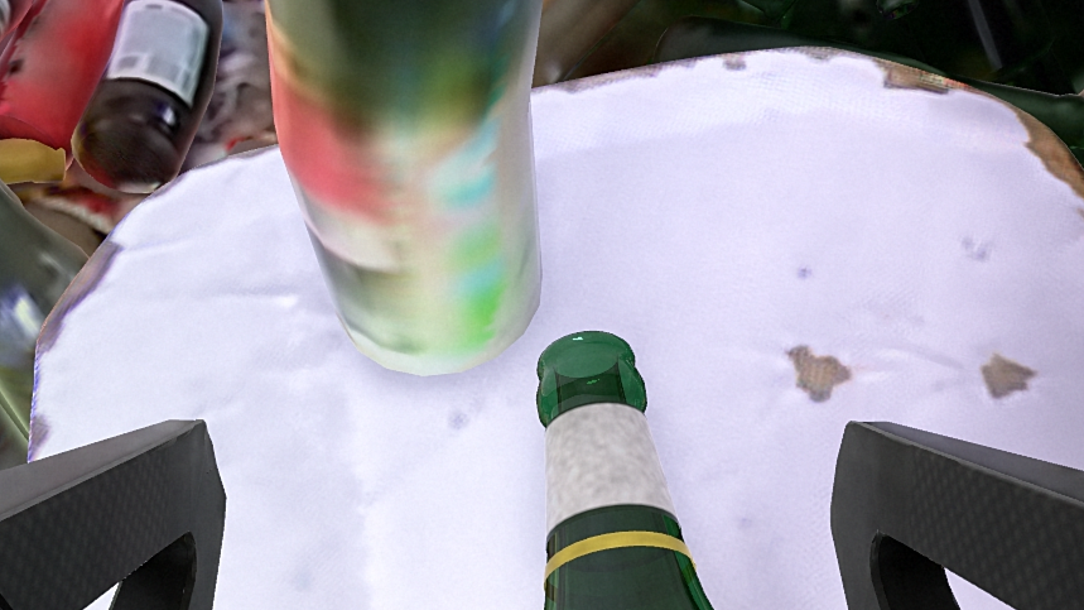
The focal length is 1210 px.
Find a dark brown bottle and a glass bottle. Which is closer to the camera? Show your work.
Dark brown bottle: pixel (153, 138), depth ≈ 71.9 cm
Glass bottle: pixel (441, 243), depth ≈ 30.7 cm
Depths: 30.7 < 71.9
Closer: glass bottle
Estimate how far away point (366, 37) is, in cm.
25.1
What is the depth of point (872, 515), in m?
0.120
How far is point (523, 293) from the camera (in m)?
0.349
